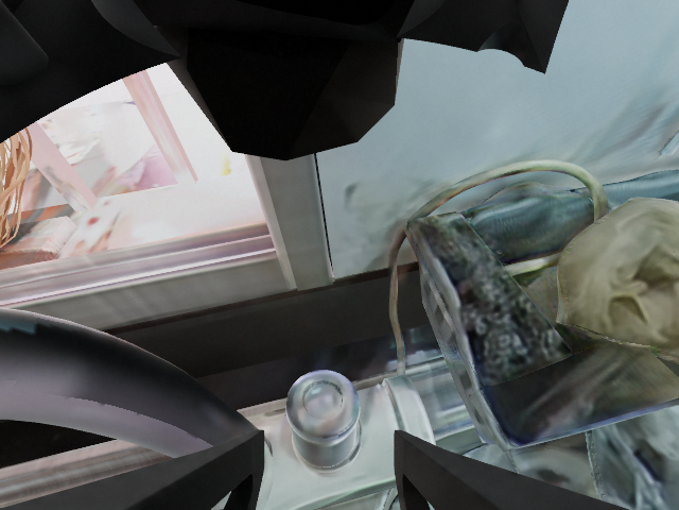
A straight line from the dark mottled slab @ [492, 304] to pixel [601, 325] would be 6 centimetres long.
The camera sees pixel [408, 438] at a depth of 9 centimetres.
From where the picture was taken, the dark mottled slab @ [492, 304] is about 18 centimetres away.
